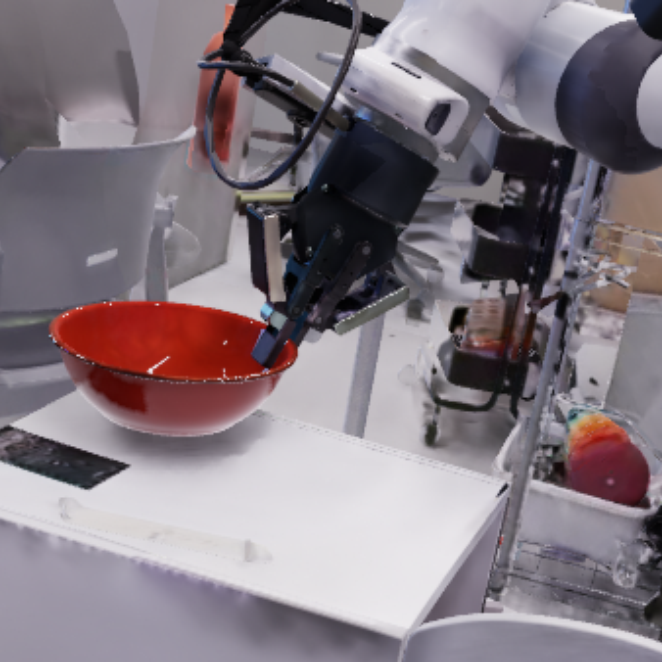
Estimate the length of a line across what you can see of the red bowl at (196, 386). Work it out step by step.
Real span ≈ 13.6 cm
Edge pixels: (66, 369), (287, 369)
Apparent span = 287 − 66 = 221 px
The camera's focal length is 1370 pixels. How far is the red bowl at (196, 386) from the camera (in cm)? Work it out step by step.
Depth = focal length × real span ÷ apparent span = 1370 × 13.6 ÷ 221 = 84.3 cm
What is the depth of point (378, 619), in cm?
72.1
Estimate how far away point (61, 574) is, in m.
0.745
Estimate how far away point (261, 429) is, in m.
0.943
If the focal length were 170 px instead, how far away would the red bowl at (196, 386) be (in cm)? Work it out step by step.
Depth = focal length × real span ÷ apparent span = 170 × 13.6 ÷ 221 = 10.5 cm
